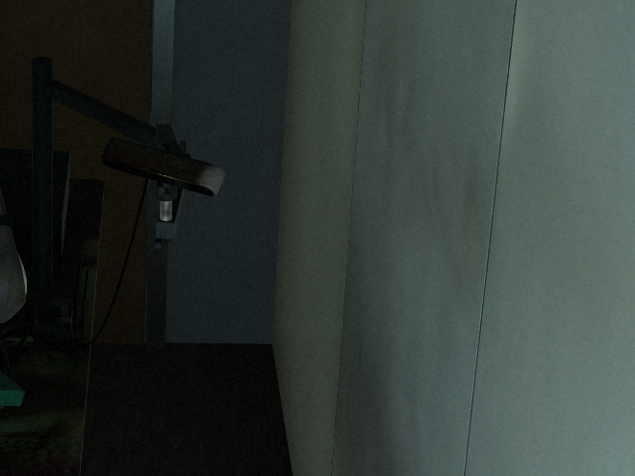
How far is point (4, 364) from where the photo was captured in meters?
2.881

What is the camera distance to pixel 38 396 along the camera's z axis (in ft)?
9.168

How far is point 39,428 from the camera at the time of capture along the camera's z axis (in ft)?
8.875

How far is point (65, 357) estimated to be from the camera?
2.921 meters

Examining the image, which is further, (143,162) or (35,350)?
(35,350)

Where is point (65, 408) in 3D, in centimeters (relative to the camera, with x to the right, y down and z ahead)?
(-39.8, 26.9, 276.7)

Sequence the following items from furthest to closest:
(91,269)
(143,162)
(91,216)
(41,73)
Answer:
(91,216)
(91,269)
(41,73)
(143,162)

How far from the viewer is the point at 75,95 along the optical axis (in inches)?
110.19

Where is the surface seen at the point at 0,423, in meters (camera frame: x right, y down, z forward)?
(-0.491, 0.287, 2.709)

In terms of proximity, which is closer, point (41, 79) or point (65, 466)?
point (65, 466)

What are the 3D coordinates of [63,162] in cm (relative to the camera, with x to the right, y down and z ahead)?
(-50.6, -15.1, 347.4)

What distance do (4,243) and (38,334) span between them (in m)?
0.784

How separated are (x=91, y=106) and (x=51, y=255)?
33.8 centimetres

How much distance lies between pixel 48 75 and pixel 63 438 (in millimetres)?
597

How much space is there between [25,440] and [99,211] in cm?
89.7

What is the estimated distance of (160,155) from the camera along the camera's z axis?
2241mm

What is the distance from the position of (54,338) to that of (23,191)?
0.456 metres

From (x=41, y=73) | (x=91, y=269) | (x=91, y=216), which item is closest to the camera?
(x=41, y=73)

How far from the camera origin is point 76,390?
9.253ft

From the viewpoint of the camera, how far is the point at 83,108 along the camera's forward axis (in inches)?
109.69

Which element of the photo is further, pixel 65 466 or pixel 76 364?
pixel 76 364

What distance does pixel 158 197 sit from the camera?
2289 millimetres

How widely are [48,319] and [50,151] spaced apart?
0.289 meters
